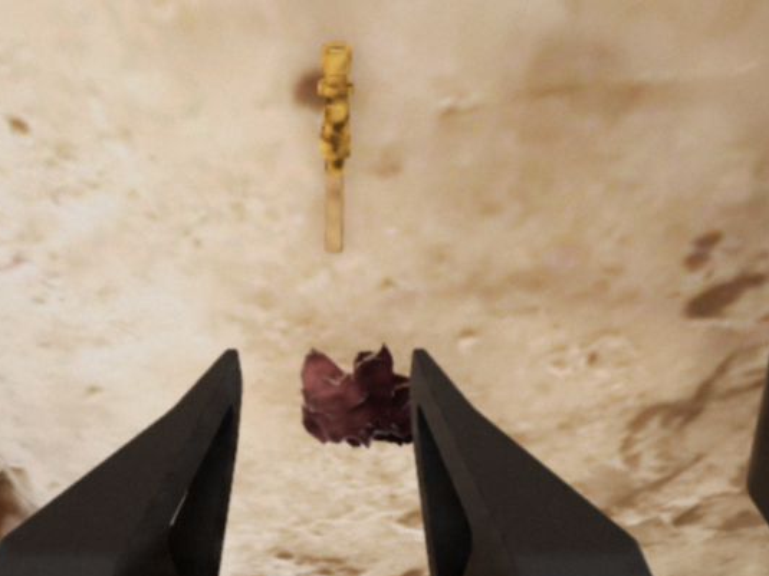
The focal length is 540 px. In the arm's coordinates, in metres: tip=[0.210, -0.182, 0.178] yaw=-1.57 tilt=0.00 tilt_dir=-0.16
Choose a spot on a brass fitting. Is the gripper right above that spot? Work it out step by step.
Brass fitting: pixel (334, 134)
Spot straight below the gripper: (329, 144)
Offset right in the image ~ 0.003 m
Offset up in the image ~ 0.005 m
Image right, in the arm's axes = (cos(yaw), sin(yaw)) = (cos(-1.57), sin(-1.57)) = (0.001, -1.000)
Image up, in the arm's axes = (-sin(yaw), cos(yaw)) = (1.000, 0.001)
Move = offset right * image right + offset up * image up = 0.003 * (0.001, -1.000) + 0.005 * (1.000, 0.001) = (0.005, -0.003) m
Target = tip + move = (0.210, -0.182) + (0.005, -0.003) = (0.215, -0.185) m
Length of the move = sqrt(0.005**2 + (-0.003)**2) = 0.006 m
Lined up (within 0.02 m)? 0.006 < 0.02, so yes
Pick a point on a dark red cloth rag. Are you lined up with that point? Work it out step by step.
Dark red cloth rag: pixel (381, 398)
Spot straight below the gripper: (329, 144)
Offset right in the image ~ 0.034 m
Offset up in the image ~ -0.160 m
Image right, in the arm's axes = (cos(yaw), sin(yaw)) = (cos(-1.57), sin(-1.57)) = (0.001, -1.000)
Image up, in the arm's axes = (-sin(yaw), cos(yaw)) = (1.000, 0.001)
Move = offset right * image right + offset up * image up = 0.034 * (0.001, -1.000) + (-0.160) * (1.000, 0.001) = (-0.160, -0.034) m
Target = tip + move = (0.210, -0.182) + (-0.160, -0.034) = (0.050, -0.216) m
Length of the move = sqrt((-0.160)**2 + (-0.034)**2) = 0.164 m
Lined up (within 0.02 m)? 0.164 >= 0.02, so no
